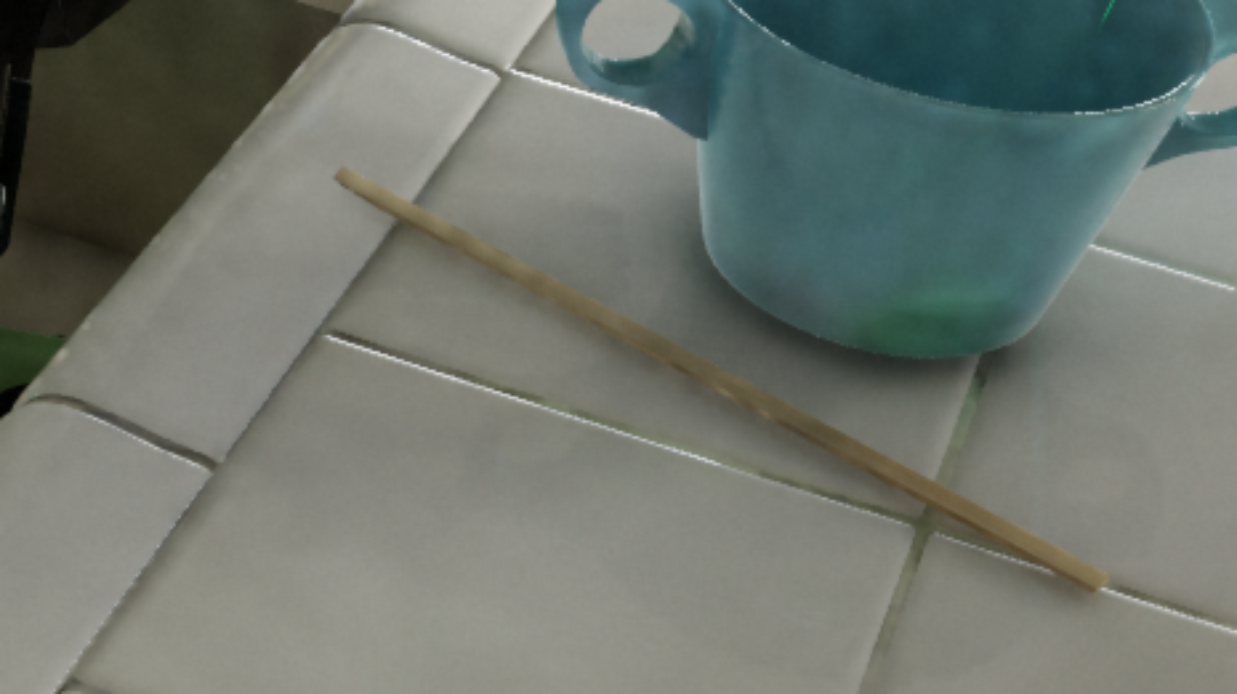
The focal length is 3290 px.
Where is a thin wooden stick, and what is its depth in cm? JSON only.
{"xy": [1052, 557], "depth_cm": 56.3}
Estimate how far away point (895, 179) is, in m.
0.582
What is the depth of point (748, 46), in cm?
58.7
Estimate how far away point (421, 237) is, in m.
0.630
